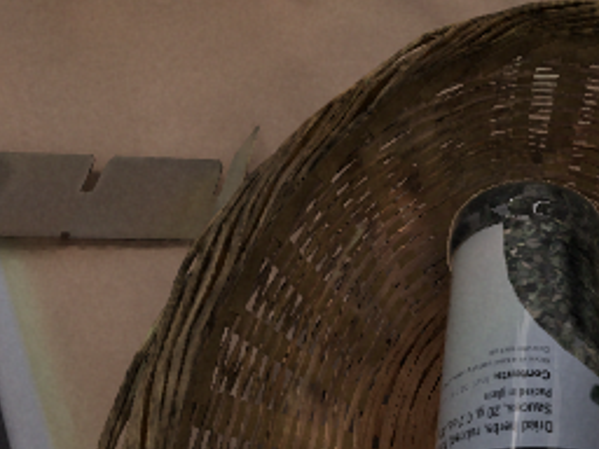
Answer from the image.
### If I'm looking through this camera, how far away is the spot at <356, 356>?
0.164 m

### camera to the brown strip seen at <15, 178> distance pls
0.276 m

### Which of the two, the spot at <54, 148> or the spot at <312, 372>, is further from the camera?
the spot at <54, 148>

